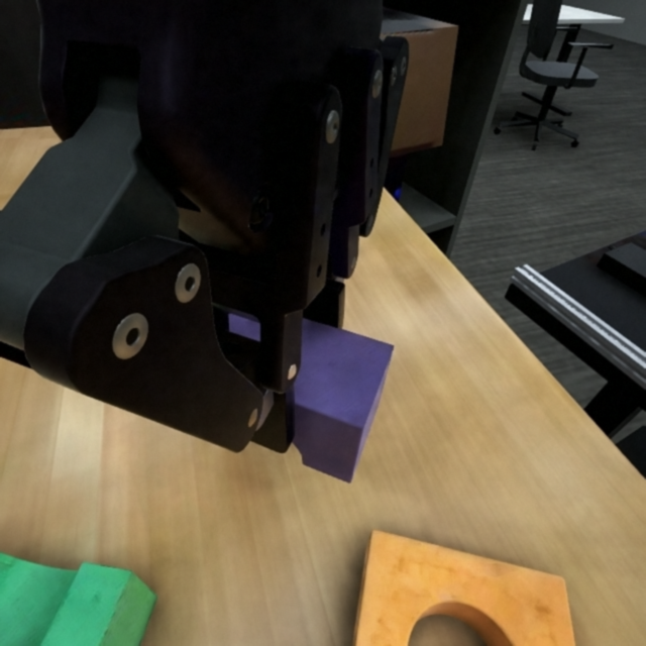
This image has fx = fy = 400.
Who is nearer to the camera, the purple block at pixel (346, 392) or the light orange block at pixel (505, 606)?
(A) the light orange block
(B) the purple block
Answer:
B
Who is nearer to the camera, the spot at pixel (457, 578) or the spot at pixel (220, 402)?
(A) the spot at pixel (457, 578)
(B) the spot at pixel (220, 402)
Answer:
B
Who is nearer to the camera, the spot at pixel (102, 106) or the spot at pixel (144, 634)?
(A) the spot at pixel (144, 634)
(B) the spot at pixel (102, 106)
Answer:
B
Who is nearer to the camera, the spot at pixel (558, 388) or the spot at pixel (266, 613)?
(A) the spot at pixel (558, 388)
(B) the spot at pixel (266, 613)
Answer:
B
how far away is the spot at pixel (377, 585) from the camera in this shot
(A) 24.4 cm
(B) 15.1 cm
(C) 5.7 cm
(D) 9.3 cm
Answer:
B
How far is the light orange block at pixel (505, 606) to the purple block at pixel (346, 392)?
(A) 7.1 cm
(B) 10.2 cm
Answer:
B
